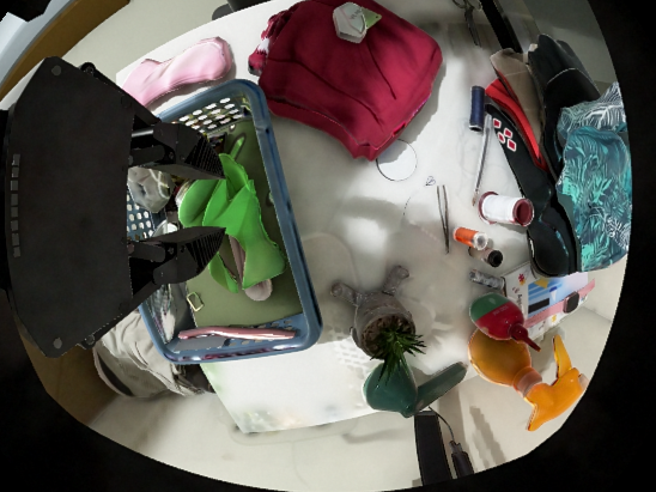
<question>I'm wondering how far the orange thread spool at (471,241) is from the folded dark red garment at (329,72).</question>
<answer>around 247 mm</answer>
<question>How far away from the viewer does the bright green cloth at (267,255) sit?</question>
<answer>around 266 mm</answer>
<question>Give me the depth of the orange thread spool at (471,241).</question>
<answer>around 271 mm</answer>
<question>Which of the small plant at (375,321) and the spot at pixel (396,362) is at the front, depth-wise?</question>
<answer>the spot at pixel (396,362)</answer>
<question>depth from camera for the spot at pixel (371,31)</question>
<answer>around 240 mm</answer>
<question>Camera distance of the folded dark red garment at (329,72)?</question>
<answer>around 250 mm</answer>
